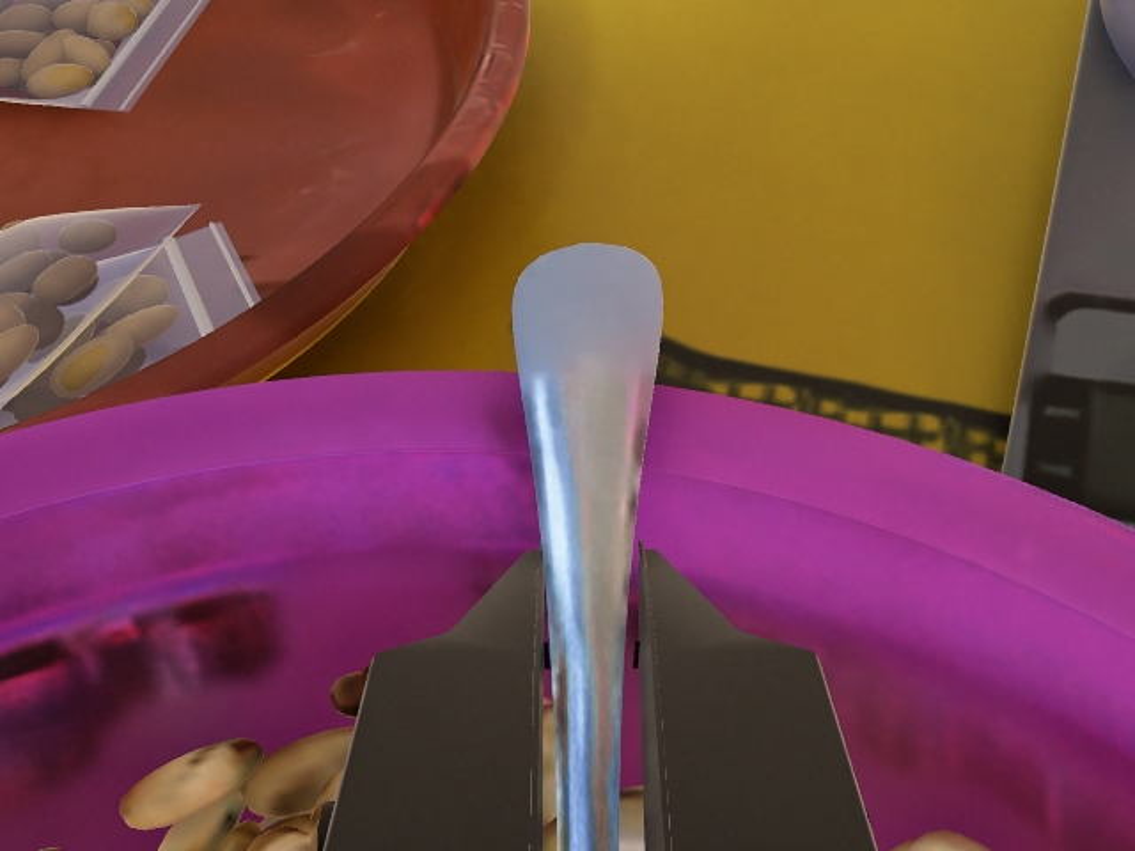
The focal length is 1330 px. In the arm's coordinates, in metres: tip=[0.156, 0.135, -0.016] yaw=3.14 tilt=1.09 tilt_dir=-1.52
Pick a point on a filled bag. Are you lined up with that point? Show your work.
Filled bag: at (52, 249)
Going straight down, the gripper lands at: (603, 660)
Offset right in the picture ~ -0.102 m
Offset up in the picture ~ 0.107 m
Picture right, in the arm's axes = (cos(yaw), sin(yaw)) = (cos(3.14), sin(3.14)) = (-1.000, 0.002)
Picture up, in the arm's axes = (-sin(yaw), cos(yaw)) = (-0.002, -1.000)
Move = offset right * picture right + offset up * picture up = -0.102 * (-1.000, 0.002) + 0.107 * (-0.002, -1.000) = (0.102, -0.107) m
New position = tip + move = (0.156, 0.135) + (0.102, -0.107) = (0.258, 0.028) m
Distance to move = sqrt(0.102**2 + (-0.107)**2) = 0.148 m
Lined up (within 0.02 m)? 0.148 >= 0.02, so no
